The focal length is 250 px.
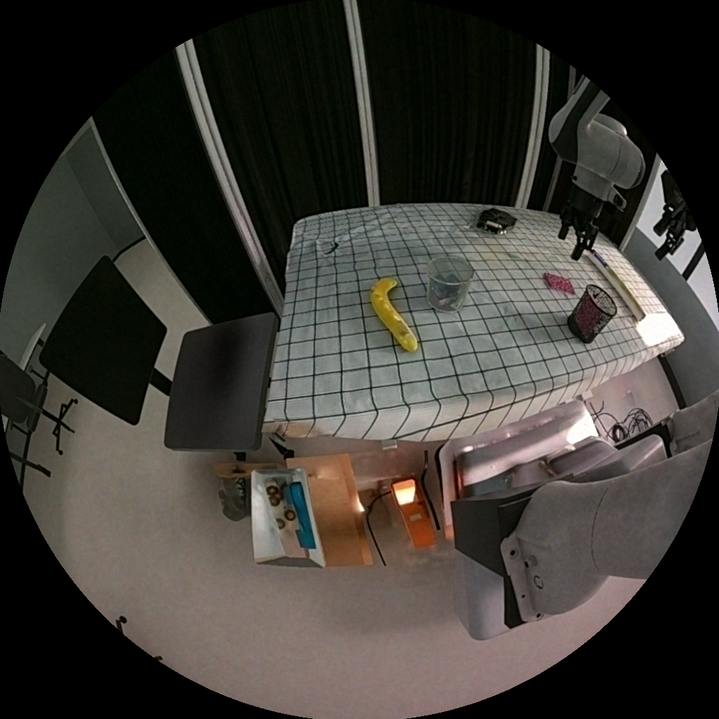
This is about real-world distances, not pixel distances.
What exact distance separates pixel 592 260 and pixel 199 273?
5.565 feet

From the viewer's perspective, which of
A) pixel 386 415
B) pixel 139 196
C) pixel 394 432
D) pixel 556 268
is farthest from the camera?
pixel 139 196

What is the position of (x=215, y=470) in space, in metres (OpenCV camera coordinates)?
(-0.648, 0.499, 0.923)

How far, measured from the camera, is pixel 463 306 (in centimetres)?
47.2

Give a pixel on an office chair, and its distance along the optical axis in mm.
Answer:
[109,340], 486 mm

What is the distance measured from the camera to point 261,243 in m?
0.930

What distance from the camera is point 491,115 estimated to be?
0.503 meters

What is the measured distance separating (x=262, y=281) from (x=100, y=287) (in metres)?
0.717

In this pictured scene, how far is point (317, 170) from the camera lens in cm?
79.4

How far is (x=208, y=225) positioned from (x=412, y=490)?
132.0 centimetres

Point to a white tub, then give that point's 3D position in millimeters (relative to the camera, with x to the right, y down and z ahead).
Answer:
(269, 540), at (-310, 621, 663)

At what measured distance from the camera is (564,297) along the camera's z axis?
1.527ft

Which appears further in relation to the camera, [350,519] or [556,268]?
[350,519]

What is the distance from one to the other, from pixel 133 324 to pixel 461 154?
1.367 m

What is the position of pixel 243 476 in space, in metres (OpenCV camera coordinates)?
(-0.507, 0.510, 0.926)

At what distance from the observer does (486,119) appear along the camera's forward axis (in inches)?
20.57

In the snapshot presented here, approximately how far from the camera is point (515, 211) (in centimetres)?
71.8

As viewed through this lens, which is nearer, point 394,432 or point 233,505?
point 394,432

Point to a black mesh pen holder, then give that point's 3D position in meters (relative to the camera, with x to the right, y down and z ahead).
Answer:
(571,325), at (0.478, -0.077, 0.415)

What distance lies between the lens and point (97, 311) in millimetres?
435

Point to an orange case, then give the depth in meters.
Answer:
(414, 517), 0.756 meters

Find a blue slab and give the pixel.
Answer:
(301, 510)

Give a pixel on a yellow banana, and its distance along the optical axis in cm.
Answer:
(392,318), 43.3 cm
